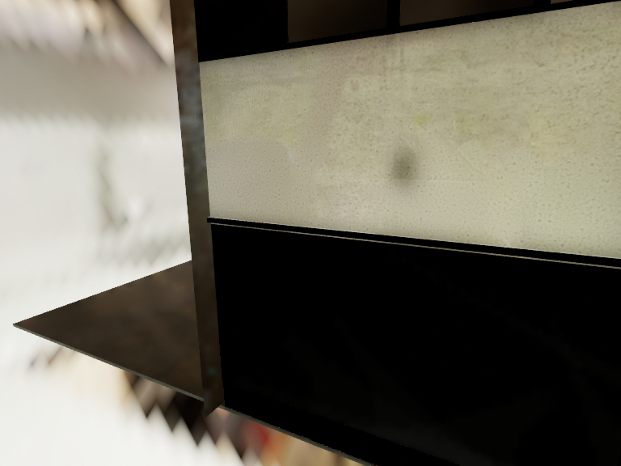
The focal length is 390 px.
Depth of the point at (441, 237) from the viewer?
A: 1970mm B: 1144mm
B
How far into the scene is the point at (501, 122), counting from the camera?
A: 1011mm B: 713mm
A
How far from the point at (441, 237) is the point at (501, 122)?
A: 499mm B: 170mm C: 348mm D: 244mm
C
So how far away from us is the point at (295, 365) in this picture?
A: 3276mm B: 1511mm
B
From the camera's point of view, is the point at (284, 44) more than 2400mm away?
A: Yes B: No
B
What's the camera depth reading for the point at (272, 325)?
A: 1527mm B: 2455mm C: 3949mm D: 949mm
A
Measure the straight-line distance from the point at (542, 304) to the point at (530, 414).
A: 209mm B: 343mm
B
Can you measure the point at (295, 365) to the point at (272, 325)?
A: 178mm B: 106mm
A
